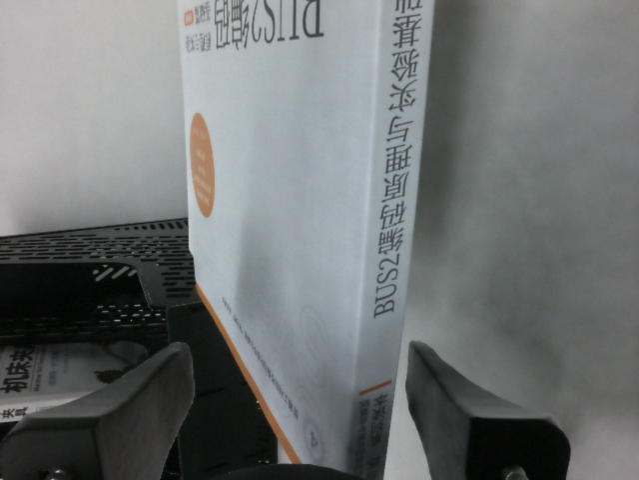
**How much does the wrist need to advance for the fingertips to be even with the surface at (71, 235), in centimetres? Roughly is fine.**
Around 35 centimetres to go.

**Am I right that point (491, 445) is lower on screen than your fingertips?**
Yes.

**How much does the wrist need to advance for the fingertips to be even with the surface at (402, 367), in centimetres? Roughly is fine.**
Around 5 centimetres to go.

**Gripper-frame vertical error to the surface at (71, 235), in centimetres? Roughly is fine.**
The gripper's vertical error to the surface at (71, 235), expressed in its own frame, is 5 centimetres down.

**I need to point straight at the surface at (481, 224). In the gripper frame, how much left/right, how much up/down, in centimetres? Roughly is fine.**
It's 7 centimetres to the right and 5 centimetres up in the gripper's frame.

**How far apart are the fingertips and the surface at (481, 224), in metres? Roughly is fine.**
Distance is 0.09 metres.

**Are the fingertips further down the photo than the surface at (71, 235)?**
Yes.

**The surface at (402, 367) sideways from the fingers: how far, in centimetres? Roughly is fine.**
5 centimetres to the right, approximately.

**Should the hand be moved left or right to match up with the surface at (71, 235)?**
My answer: left.

